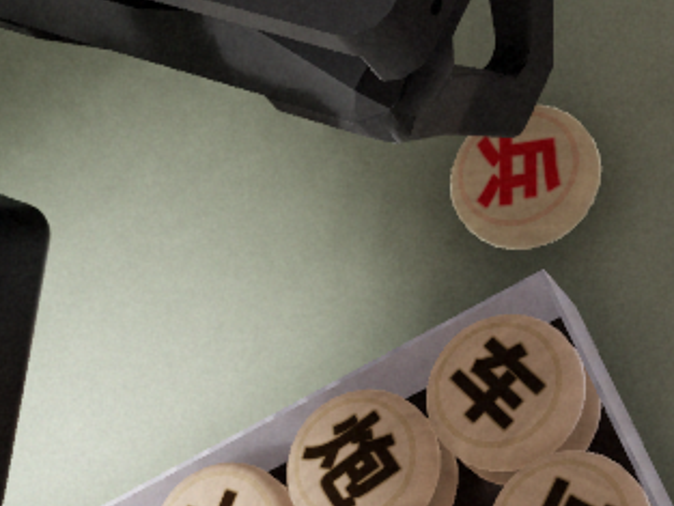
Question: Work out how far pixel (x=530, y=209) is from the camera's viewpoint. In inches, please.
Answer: 16.9 inches or so.

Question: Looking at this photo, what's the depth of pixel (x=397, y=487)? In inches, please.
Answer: The depth is 16.0 inches.

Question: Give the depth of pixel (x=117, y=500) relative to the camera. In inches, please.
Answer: It's 16.8 inches away.

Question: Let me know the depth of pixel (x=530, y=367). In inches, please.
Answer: Somewhere near 16.0 inches.

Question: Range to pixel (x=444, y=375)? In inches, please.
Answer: It's about 16.2 inches away.

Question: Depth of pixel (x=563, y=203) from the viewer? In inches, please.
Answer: Roughly 16.8 inches from the viewpoint.

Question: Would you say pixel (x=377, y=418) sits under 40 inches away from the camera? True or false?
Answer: true

